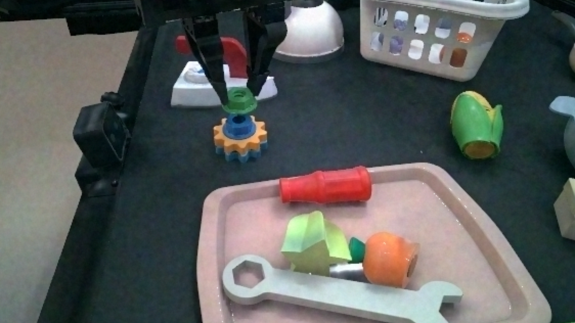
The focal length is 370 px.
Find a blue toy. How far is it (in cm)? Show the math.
Location: (241, 128)
Edge pixels: (223, 126), (256, 128)
Apparent span = √((256 - 223)² + (128 - 126)²) = 33 px
Actual span ≈ 3.3 cm
Depth = focal length · actual span / apparent span = 370 · 3.3 / 33 = 37.0 cm
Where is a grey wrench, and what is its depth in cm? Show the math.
Location: (337, 294)
Edge pixels: (222, 278), (439, 308)
Apparent span = √((439 - 222)² + (308 - 278)²) = 219 px
Actual span ≈ 13.9 cm
Depth = focal length · actual span / apparent span = 370 · 13.9 / 219 = 23.5 cm
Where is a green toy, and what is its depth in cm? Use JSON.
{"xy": [248, 102], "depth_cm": 34.8}
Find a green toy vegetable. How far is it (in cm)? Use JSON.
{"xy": [325, 241], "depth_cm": 24.0}
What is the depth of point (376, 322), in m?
0.237
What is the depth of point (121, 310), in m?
0.248
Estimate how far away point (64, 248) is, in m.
0.288
